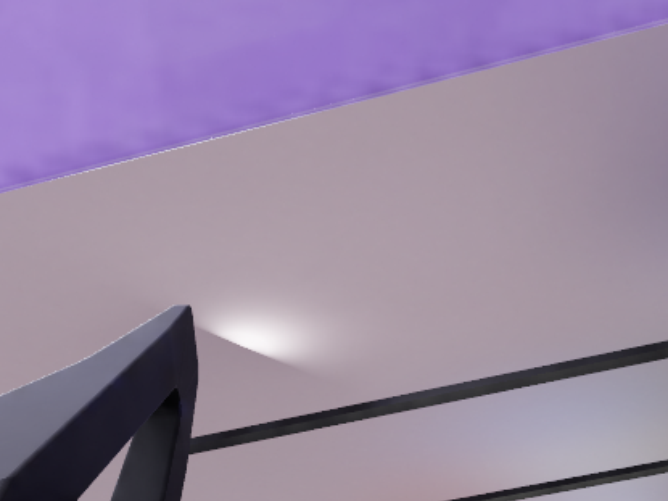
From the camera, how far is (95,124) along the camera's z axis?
224 mm

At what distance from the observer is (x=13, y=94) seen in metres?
0.227

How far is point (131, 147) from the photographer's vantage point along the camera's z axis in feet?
0.734

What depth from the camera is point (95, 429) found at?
13.1 centimetres

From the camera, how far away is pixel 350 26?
211 millimetres

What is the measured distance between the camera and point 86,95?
0.734ft

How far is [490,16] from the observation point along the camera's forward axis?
20.5cm

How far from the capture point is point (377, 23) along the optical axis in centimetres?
20.9

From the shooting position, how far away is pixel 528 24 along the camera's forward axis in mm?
204

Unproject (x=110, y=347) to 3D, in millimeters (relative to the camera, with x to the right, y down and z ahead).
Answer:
(-30, 13, 153)
